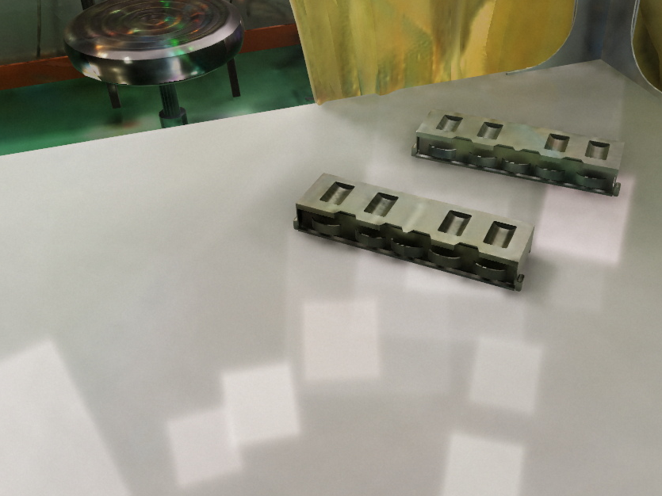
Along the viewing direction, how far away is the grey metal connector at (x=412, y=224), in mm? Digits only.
338
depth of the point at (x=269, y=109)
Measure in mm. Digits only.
1894
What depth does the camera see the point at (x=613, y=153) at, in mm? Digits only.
380
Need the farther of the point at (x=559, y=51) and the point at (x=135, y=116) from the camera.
point at (x=135, y=116)
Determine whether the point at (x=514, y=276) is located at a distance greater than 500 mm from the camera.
no
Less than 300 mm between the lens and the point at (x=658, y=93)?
no
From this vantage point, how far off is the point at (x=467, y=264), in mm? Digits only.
332
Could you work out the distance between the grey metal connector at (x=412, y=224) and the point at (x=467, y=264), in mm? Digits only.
32
